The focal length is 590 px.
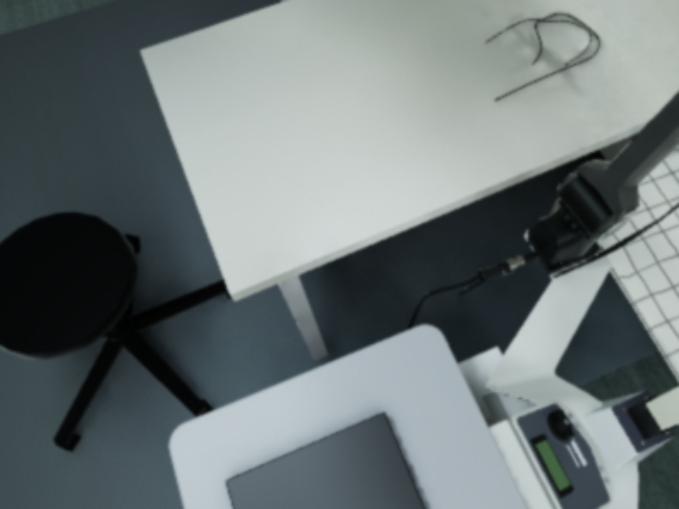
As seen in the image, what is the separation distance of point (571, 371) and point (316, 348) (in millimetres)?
719

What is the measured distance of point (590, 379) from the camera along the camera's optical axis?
1.598 metres

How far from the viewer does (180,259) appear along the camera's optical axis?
1.873m

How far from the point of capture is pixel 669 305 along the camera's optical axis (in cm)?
91.2

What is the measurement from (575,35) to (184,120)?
0.805 meters

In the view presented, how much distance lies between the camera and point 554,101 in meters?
1.103

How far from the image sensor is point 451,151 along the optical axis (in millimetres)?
1075

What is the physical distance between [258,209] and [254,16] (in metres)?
0.477

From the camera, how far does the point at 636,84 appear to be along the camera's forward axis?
1105 mm

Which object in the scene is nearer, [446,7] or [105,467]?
[446,7]

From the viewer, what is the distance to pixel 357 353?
2.830 feet

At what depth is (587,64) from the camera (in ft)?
3.728

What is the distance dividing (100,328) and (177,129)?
46.5 centimetres

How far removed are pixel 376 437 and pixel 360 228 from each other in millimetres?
373

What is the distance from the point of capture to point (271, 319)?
1760mm

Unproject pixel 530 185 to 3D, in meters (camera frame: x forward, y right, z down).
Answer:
(1.877, 0.626, -0.224)

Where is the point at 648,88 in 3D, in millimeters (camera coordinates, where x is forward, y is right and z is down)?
(1099, 601, -323)

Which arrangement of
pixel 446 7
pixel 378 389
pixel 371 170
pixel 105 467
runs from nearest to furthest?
1. pixel 378 389
2. pixel 371 170
3. pixel 446 7
4. pixel 105 467

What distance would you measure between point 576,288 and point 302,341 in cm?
94.5

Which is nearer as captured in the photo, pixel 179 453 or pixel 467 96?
pixel 179 453

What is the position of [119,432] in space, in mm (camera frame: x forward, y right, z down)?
(1659, -601, 490)

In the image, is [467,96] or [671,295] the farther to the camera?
[467,96]

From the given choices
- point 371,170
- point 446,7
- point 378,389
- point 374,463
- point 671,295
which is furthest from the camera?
point 446,7
